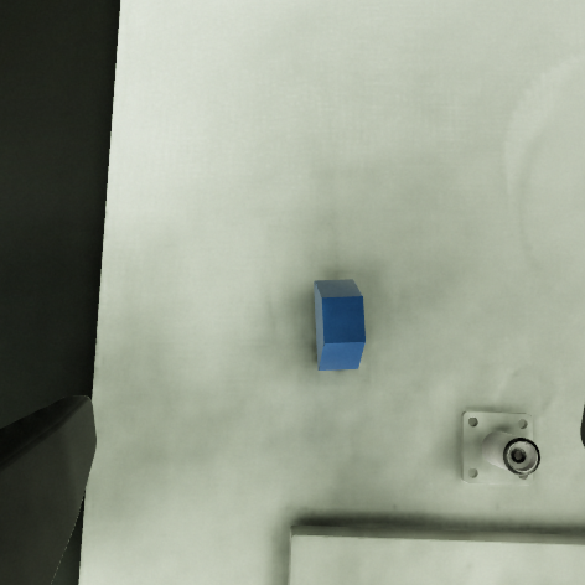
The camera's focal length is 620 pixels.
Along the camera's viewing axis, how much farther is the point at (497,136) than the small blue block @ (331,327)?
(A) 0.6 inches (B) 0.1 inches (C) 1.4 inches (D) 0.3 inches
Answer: C
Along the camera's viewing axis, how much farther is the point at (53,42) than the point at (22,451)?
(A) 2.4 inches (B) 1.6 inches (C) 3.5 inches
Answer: C
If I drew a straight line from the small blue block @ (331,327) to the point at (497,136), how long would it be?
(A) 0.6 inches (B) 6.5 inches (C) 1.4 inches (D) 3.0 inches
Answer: D
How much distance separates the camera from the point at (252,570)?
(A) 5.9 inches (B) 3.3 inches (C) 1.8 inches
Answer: A
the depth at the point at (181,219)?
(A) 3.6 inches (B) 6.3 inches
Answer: B
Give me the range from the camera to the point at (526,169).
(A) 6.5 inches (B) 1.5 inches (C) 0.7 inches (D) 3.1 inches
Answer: A
